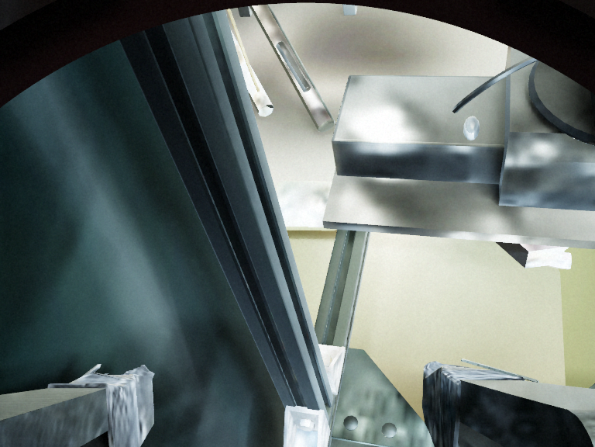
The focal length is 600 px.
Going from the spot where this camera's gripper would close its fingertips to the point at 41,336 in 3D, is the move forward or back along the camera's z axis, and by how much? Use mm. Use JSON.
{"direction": "back", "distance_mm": 20}

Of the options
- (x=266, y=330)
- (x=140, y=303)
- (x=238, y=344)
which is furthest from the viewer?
(x=238, y=344)

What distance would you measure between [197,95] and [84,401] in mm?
76

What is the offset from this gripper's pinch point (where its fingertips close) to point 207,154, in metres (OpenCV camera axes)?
(-0.024, -0.060, 0.019)

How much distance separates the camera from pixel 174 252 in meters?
0.23

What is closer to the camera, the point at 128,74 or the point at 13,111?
the point at 13,111

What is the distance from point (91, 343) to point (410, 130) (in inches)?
11.26

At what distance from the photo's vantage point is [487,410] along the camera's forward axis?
110mm

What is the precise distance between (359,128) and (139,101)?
0.23m

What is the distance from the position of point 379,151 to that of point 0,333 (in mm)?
312

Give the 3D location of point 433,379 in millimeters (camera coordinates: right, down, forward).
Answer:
(32, 36, 140)

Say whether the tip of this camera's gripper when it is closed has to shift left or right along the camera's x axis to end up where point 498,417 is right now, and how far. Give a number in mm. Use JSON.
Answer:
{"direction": "right", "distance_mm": 37}

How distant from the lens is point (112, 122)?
18.2 cm

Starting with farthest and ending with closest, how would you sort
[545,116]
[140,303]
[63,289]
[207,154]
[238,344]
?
[545,116]
[238,344]
[140,303]
[207,154]
[63,289]

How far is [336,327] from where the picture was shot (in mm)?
362

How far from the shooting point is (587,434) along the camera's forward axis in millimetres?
76

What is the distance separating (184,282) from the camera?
0.799 feet

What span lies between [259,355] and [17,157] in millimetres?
241

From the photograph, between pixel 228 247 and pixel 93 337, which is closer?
pixel 93 337

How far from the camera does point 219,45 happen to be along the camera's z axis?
0.15 metres

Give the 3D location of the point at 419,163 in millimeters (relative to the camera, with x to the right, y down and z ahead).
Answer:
(82, -40, 402)

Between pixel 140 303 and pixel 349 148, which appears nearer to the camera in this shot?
pixel 140 303

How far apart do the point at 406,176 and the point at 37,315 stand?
1.038 ft

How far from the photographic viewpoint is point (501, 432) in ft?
0.34

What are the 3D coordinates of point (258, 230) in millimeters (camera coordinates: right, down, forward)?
(-12, 2, 189)

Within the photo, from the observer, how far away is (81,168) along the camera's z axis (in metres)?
0.16

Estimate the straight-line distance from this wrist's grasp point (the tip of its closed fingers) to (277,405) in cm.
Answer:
24.5
